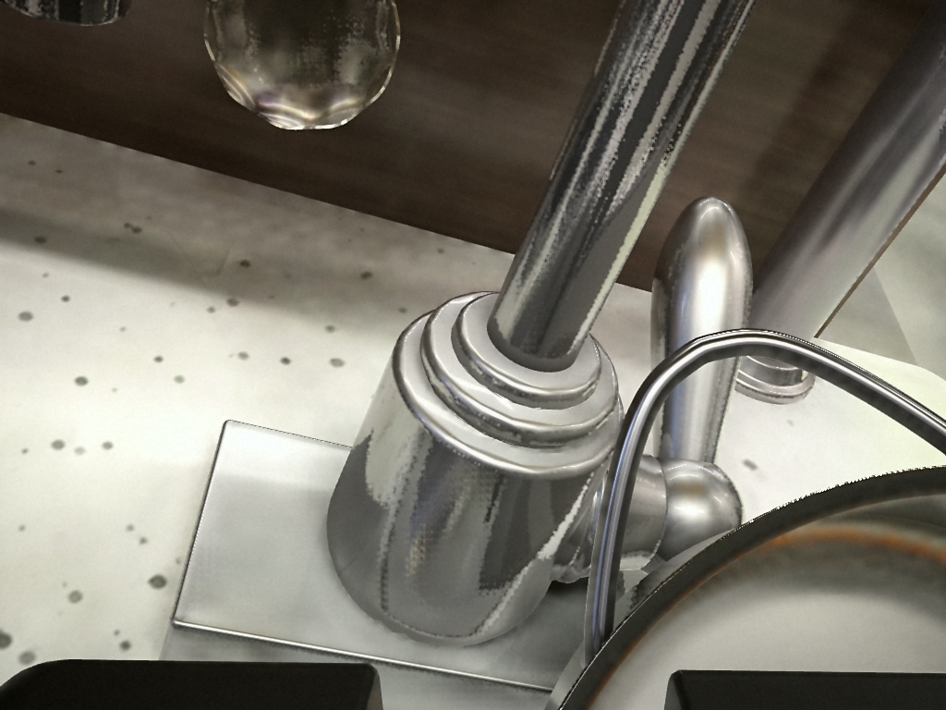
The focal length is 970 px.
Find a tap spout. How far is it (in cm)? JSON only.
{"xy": [591, 237], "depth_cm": 13.8}
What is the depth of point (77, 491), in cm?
19.9
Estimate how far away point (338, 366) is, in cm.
24.9
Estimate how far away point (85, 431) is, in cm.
21.0
